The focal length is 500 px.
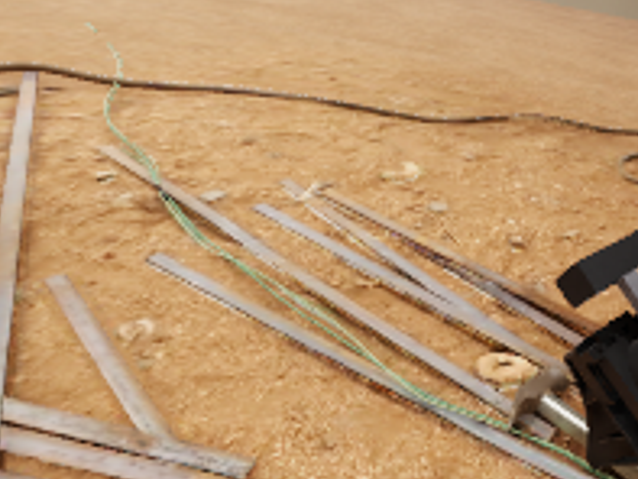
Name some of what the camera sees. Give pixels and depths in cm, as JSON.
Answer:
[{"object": "long steel strip", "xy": [542, 464], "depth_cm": 35.8}]

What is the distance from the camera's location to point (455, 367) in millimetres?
472

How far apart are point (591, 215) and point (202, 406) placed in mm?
642

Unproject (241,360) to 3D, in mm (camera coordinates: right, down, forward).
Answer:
(-61, 118, 512)

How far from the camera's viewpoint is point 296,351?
1.704ft

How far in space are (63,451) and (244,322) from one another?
0.185m

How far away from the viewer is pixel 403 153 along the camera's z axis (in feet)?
3.038

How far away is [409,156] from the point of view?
3.007ft

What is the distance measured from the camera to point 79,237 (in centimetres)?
69.5

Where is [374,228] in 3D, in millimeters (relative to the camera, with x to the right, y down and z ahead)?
(87, -13, 716)

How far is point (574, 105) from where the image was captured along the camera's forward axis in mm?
1294

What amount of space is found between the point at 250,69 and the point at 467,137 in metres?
0.525

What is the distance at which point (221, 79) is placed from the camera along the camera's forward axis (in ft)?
4.037

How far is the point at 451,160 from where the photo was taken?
0.917 meters
